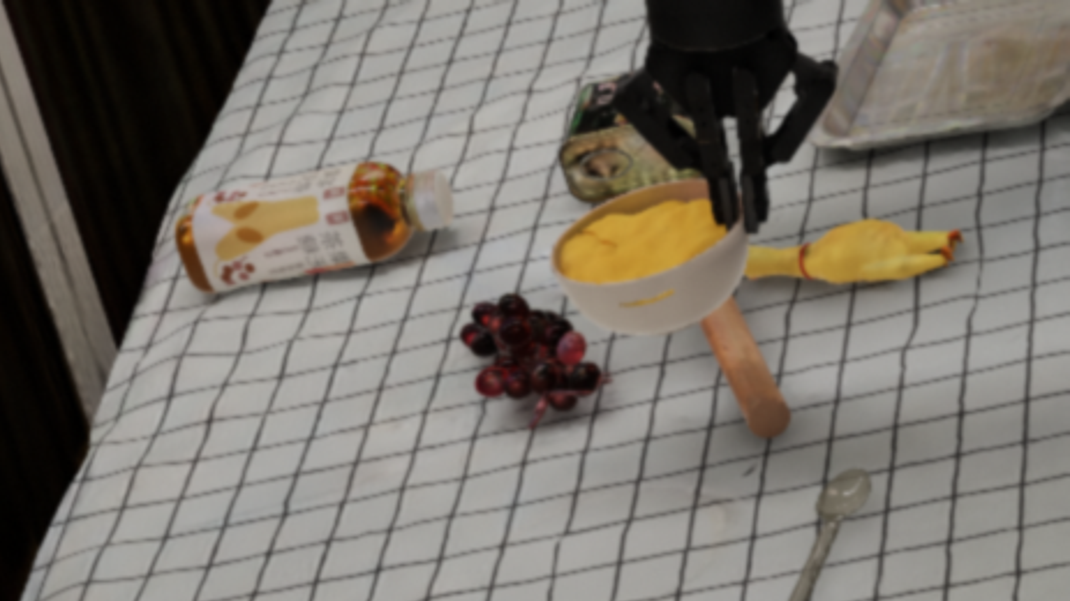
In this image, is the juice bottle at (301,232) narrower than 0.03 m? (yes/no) No.
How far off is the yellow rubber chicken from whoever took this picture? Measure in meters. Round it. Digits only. 2.6
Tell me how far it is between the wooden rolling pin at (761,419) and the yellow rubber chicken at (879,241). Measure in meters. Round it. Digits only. 0.2
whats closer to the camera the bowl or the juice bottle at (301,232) bowl
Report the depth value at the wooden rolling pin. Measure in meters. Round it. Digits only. 2.4
